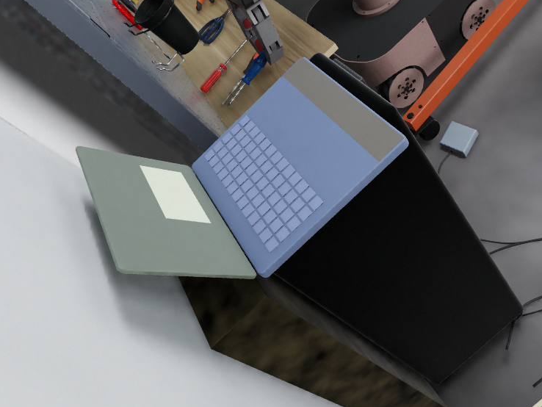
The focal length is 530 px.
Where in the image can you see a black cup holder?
(172, 34)

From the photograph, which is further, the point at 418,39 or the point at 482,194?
the point at 418,39

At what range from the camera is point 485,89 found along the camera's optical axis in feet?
5.45

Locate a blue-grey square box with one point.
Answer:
[457,137]

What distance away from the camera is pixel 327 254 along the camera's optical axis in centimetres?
79.1

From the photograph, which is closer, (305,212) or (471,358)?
(305,212)

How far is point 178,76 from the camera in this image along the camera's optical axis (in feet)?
4.03

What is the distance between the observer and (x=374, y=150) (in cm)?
64.6

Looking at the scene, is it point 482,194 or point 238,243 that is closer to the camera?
point 238,243

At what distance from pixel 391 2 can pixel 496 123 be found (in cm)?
51.6

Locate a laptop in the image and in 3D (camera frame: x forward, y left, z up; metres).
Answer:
[324,153], at (0.693, -0.071, 0.066)

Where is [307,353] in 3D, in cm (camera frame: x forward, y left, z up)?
(83.8, -5.8, -24.0)

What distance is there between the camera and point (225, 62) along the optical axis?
4.515 feet

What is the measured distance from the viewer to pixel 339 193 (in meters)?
0.65

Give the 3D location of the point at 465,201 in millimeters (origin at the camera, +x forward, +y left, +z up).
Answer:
(1507, -562, 5)

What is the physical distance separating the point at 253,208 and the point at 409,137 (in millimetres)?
235

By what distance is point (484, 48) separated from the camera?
160.1 cm

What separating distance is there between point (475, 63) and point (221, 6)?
33.25 inches

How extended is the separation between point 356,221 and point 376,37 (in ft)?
3.55

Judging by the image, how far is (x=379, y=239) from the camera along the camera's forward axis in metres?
0.82
